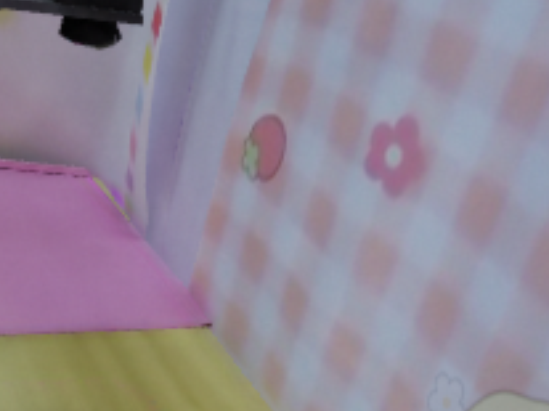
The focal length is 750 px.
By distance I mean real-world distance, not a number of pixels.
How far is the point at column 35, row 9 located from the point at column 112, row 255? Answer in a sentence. Going straight from the point at column 35, row 9 to the point at column 112, row 255 covers 11.4 inches.
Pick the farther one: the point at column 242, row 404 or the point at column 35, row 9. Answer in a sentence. Between the point at column 242, row 404 and the point at column 35, row 9, the greater distance from the camera belongs to the point at column 242, row 404.
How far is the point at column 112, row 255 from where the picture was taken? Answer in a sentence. Relative to the camera, the point at column 112, row 255 sits at a depth of 20.2 inches.
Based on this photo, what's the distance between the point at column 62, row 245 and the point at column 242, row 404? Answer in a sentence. The point at column 62, row 245 and the point at column 242, row 404 sit about 7.1 inches from each other.
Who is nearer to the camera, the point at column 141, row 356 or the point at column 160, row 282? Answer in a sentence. For the point at column 141, row 356 versus the point at column 160, row 282, closer to the camera is the point at column 141, row 356.
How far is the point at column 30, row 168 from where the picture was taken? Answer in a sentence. The point at column 30, row 168 appears at a camera distance of 24.0 inches.
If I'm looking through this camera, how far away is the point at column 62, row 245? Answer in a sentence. The depth of the point at column 62, row 245 is 20.0 inches.
